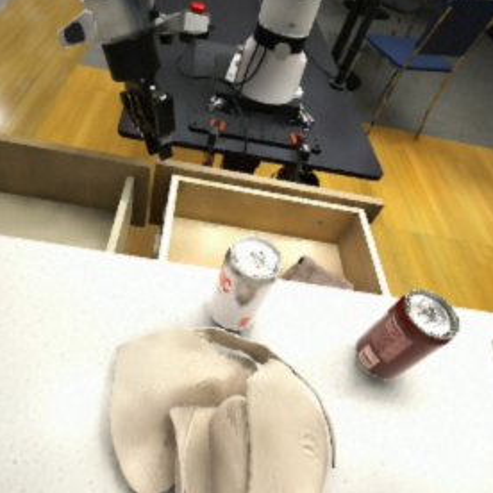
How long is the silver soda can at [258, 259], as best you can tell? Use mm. close to 110 millimeters
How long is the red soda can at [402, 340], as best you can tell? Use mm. close to 111 millimeters
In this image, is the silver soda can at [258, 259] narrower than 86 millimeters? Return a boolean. true
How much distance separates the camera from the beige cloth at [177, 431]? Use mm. Maybe 330 millimeters.
